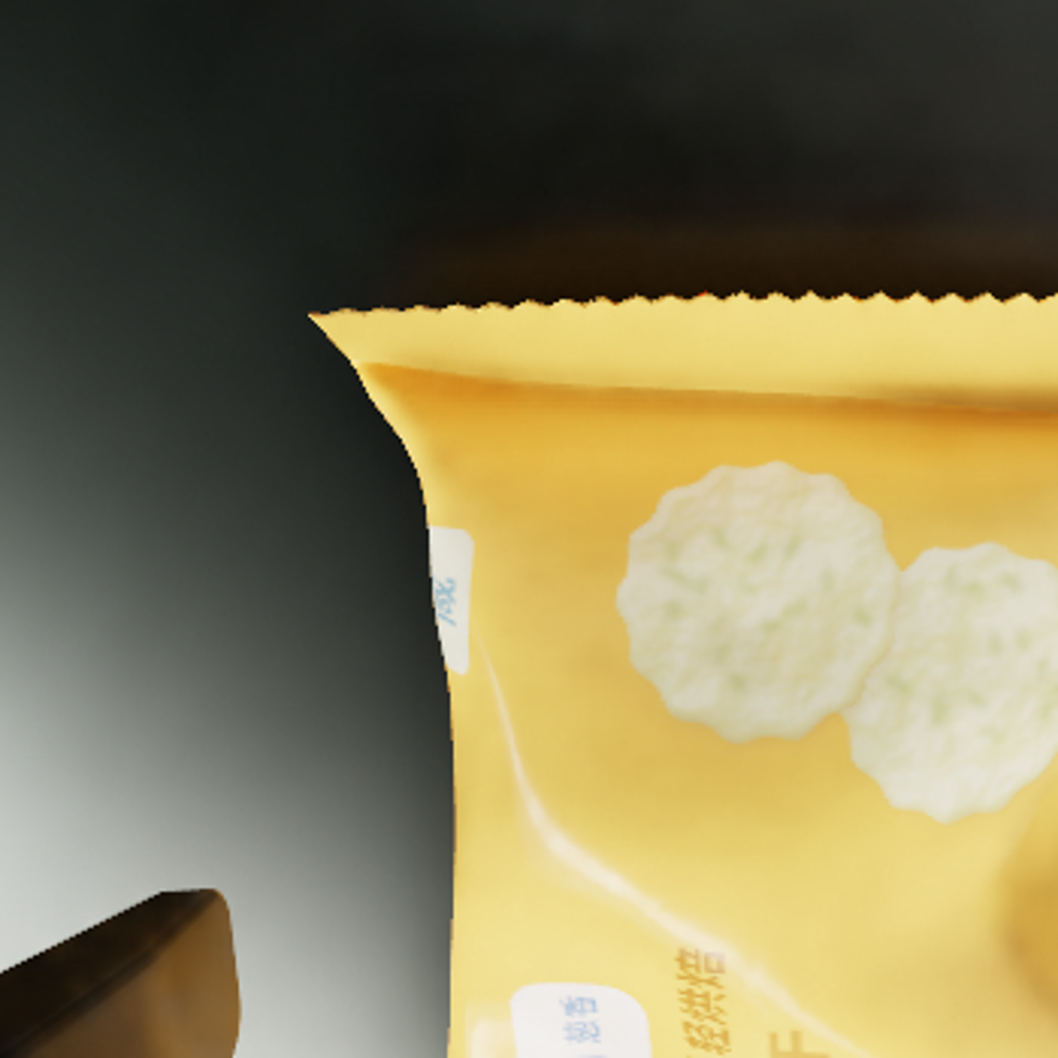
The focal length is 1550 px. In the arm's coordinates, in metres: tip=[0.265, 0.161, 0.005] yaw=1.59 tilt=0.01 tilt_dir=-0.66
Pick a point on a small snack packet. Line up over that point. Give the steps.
Small snack packet: at (959, 554)
Where the gripper would land: (814, 860)
Offset right in the picture ≈ 0.012 m
Offset up in the picture ≈ 0.021 m
Picture right, in the arm's axes = (cos(yaw), sin(yaw)) = (cos(1.59), sin(1.59)) = (-0.019, 1.000)
Picture up, in the arm's axes = (-sin(yaw), cos(yaw)) = (-1.000, -0.019)
Move = offset right * picture right + offset up * picture up = 0.012 * (-0.019, 1.000) + 0.021 * (-1.000, -0.019) = (-0.021, 0.012) m
New position = tip + move = (0.265, 0.161) + (-0.021, 0.012) = (0.244, 0.173) m
Distance to move = sqrt((-0.021)^2 + 0.012^2) = 0.024 m
Lined up already (within 0.02 m)? 0.024 >= 0.02, so no
